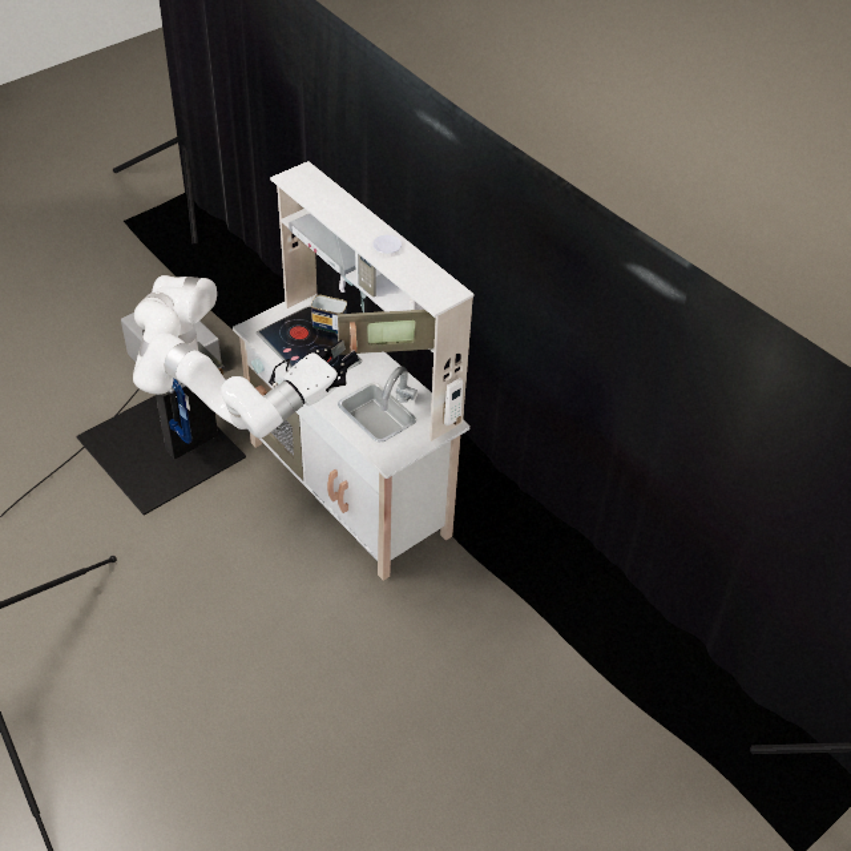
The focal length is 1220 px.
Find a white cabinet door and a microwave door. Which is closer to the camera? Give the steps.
White cabinet door: pixel (357, 500), depth ~ 340.4 cm
Microwave door: pixel (418, 322), depth ~ 291.9 cm
Comparison: 291.9 < 340.4
Closer: microwave door
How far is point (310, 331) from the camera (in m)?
3.486
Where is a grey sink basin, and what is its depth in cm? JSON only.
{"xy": [367, 402], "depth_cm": 337.7}
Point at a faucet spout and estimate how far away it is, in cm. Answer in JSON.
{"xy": [404, 388], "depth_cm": 328.9}
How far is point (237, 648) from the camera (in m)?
3.342
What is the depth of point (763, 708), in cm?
326.7
